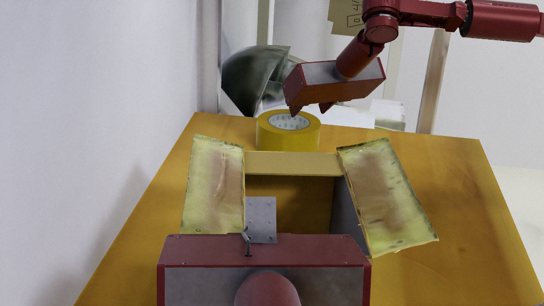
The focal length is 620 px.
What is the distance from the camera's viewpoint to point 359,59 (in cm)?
97.6

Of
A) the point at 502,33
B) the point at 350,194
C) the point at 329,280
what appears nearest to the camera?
the point at 329,280

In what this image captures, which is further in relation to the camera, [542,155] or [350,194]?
[542,155]

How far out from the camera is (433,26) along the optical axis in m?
0.961

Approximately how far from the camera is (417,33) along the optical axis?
2611 mm

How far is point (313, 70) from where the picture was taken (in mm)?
1038

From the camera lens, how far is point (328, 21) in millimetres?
2632

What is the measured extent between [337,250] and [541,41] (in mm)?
2387

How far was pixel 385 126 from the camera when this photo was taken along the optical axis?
1.726 meters

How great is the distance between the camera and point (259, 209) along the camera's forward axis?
53.5cm

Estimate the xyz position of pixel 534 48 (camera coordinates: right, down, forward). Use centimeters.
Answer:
(109.8, -43.6, 258.1)

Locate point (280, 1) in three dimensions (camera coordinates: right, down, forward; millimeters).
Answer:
(35, -641, 2619)

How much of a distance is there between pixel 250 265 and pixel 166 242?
88 millimetres

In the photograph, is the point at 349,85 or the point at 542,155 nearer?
the point at 349,85

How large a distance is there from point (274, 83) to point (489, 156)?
1.669m

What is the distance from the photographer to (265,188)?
0.852 meters

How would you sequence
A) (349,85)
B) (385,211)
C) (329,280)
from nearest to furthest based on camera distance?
1. (329,280)
2. (385,211)
3. (349,85)

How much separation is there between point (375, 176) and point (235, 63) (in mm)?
795

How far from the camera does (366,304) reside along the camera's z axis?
1.548 feet

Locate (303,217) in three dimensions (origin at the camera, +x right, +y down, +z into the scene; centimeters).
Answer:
(4.4, 9.1, 87.6)

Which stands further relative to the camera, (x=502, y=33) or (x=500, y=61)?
(x=500, y=61)

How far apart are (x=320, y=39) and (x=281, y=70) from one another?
3.678 ft

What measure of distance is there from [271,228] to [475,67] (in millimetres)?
2327
